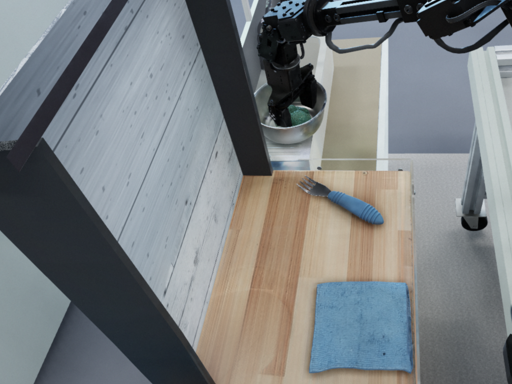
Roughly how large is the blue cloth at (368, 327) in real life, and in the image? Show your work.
Actual span ~ 11.0 cm
Endpoints: (314, 327), (411, 327)
Span in the image = 411 - 314 = 97 px
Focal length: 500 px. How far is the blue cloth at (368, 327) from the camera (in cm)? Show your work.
Depth = focal length * actual span / span in the image = 500 * 11.0 / 97 = 56.7 cm
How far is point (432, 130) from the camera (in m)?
1.478
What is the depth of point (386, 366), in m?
0.538
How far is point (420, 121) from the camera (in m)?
1.510
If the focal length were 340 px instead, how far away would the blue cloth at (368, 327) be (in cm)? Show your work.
Depth = focal length * actual span / span in the image = 340 * 11.0 / 97 = 38.6 cm
